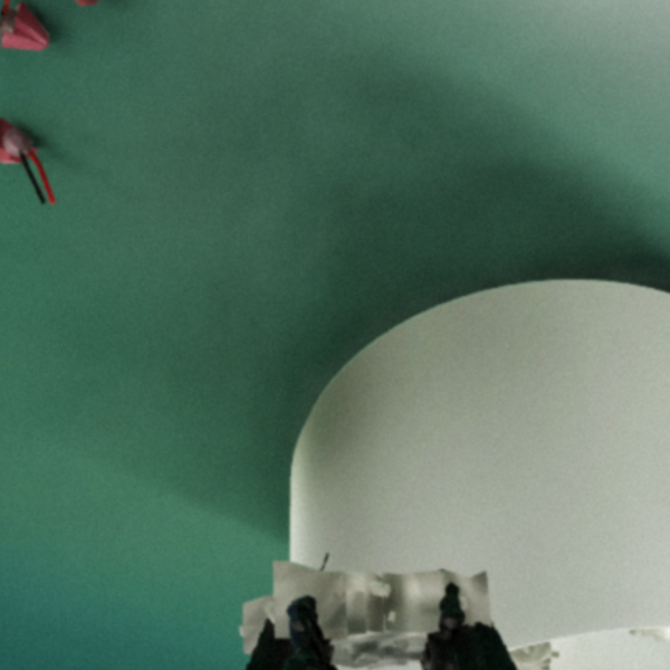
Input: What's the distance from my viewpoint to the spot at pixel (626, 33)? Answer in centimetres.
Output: 15.1
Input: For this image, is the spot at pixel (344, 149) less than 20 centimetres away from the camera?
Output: Yes
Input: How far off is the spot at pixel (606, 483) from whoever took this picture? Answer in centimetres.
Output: 14.0
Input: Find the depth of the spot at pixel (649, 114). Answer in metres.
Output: 0.158
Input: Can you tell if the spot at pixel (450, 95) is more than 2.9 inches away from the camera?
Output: Yes
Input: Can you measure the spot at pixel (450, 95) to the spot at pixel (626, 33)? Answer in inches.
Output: 0.9
